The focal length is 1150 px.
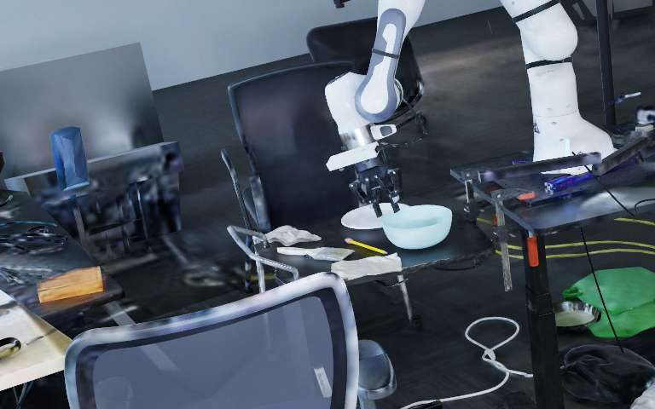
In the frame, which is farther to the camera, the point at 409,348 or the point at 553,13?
the point at 409,348

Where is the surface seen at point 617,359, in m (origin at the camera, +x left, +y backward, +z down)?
(-0.841, -3.332, 0.450)

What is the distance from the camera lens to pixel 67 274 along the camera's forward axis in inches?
129.79

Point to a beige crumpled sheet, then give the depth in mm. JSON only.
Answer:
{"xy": [291, 237], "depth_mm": 2899}

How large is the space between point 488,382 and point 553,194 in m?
1.006

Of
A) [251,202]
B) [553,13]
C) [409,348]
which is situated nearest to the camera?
[553,13]

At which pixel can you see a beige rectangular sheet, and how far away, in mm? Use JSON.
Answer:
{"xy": [392, 262], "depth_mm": 2670}

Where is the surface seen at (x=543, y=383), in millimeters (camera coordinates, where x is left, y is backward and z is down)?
(-558, -2961, 463)

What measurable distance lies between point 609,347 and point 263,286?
1160mm

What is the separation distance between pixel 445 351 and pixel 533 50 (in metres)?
1.392

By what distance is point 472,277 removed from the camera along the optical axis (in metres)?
4.361

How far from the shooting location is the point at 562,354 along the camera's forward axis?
3561 mm

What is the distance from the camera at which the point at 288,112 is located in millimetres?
3808

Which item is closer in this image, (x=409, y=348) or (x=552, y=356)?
(x=552, y=356)

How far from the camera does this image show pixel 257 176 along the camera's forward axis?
3836 mm

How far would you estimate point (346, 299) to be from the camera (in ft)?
6.715

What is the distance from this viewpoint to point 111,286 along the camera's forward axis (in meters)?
3.240

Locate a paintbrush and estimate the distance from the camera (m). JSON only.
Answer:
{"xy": [328, 256], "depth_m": 2.758}

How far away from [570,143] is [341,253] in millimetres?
611

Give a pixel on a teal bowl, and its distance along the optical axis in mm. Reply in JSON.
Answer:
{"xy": [411, 226], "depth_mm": 2842}

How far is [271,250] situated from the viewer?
9.493 feet
